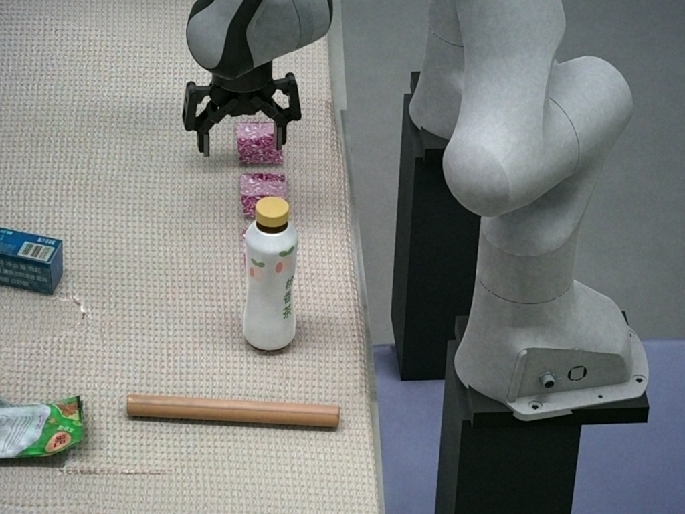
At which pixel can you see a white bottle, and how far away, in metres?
[270,246], 3.162 metres

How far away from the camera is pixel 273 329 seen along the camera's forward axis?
3237mm

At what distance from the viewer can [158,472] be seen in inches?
122.16

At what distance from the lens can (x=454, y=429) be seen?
10.697 feet

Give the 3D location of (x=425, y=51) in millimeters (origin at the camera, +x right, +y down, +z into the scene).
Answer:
(106, -262, 3555)

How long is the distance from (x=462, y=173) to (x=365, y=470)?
38.3cm

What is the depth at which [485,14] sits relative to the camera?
2.921m

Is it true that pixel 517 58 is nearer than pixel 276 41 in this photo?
Yes

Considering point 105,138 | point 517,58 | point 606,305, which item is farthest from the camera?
point 105,138

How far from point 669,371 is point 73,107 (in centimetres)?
90.4

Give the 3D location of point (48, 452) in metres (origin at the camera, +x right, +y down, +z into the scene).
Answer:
(-0.326, 0.216, 3.091)

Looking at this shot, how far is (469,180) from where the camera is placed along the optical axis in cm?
294.3

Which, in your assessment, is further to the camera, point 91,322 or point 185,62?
point 185,62

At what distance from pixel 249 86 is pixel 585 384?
573mm

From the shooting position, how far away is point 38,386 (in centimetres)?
320.7

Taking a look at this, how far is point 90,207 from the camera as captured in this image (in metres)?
3.469

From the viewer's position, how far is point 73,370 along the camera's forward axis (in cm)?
323.1

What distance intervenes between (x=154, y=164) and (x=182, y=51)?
254mm

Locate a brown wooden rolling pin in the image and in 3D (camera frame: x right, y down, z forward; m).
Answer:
(166, 403), at (-0.199, 0.166, 3.156)
